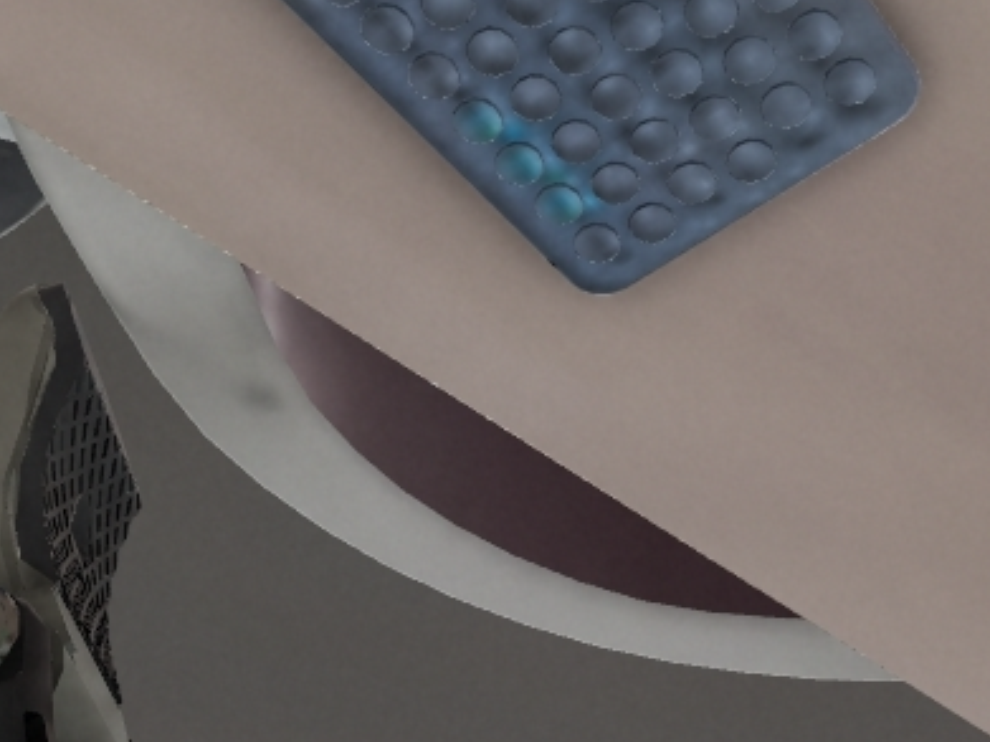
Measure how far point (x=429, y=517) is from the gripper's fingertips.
Straight-line range from the fingertips to point (x=429, y=517): 0.434 meters.
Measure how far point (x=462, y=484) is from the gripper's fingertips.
Straight-line range from the fingertips to point (x=462, y=484): 0.442 meters.
